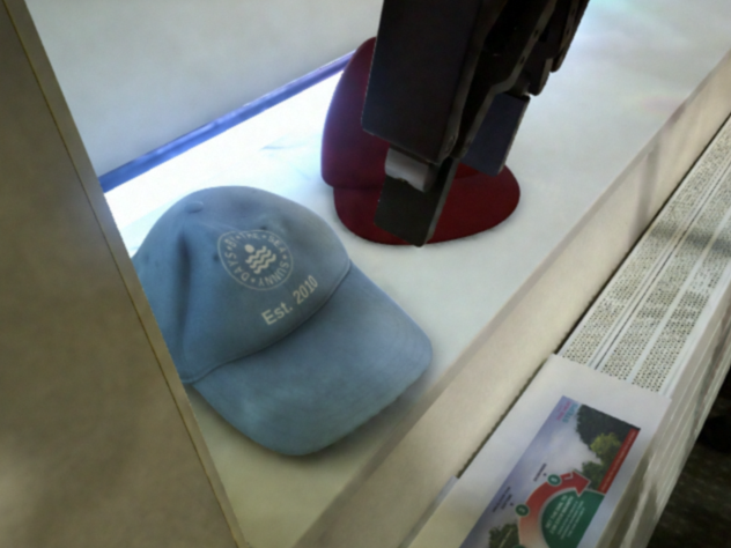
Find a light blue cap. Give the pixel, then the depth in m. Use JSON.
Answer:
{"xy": [250, 321], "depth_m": 0.424}

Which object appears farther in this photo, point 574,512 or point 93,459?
point 574,512

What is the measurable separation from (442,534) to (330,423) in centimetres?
20.7

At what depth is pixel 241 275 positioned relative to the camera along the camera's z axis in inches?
16.48

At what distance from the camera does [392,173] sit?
0.21 metres

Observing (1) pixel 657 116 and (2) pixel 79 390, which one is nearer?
(2) pixel 79 390

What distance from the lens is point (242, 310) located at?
42.0 cm

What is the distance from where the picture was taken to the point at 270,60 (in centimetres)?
76.4

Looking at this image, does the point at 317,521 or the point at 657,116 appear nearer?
the point at 317,521

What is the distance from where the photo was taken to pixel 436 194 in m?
0.22

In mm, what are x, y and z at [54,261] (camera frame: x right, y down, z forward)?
(-104, -4, 211)

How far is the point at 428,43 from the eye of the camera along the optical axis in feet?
0.54

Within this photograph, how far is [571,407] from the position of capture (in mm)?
618

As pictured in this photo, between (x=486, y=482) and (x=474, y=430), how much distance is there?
4.7 centimetres

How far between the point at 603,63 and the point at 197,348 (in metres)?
0.71

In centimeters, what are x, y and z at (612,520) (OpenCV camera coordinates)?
(20.9, 20.9, 53.6)

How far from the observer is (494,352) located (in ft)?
1.85

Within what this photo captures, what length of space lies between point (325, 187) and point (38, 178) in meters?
0.48
